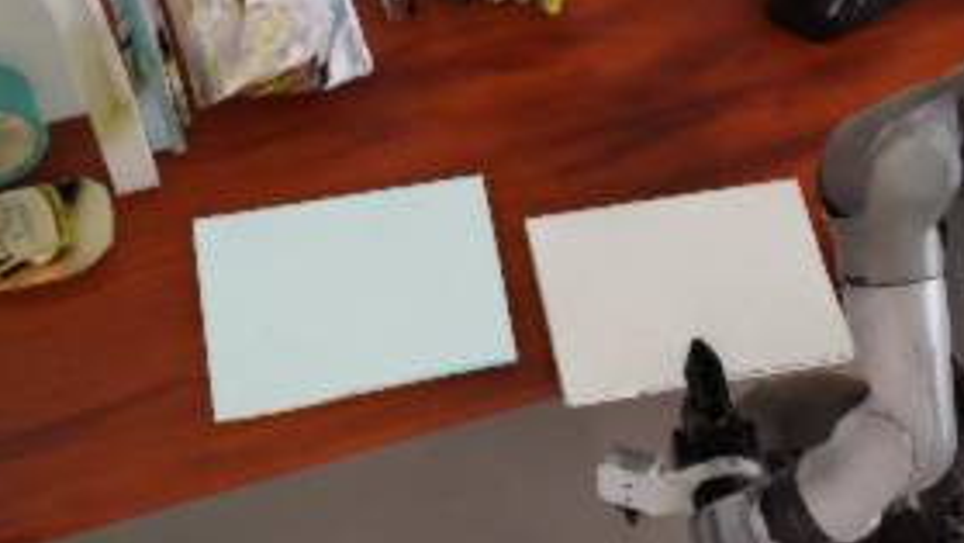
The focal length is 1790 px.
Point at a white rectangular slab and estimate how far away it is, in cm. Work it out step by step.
Location: (634, 319)
Edges: (546, 313), (825, 267)
Apparent span = √((825 − 546)² + (313 − 267)²) = 283 px
Actual span ≈ 23.0 cm
Distance = focal length × actual span / apparent span = 1790 × 23.0 / 283 = 145.5 cm
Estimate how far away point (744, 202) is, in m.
1.478
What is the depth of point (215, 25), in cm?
143.8
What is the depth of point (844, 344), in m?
1.412
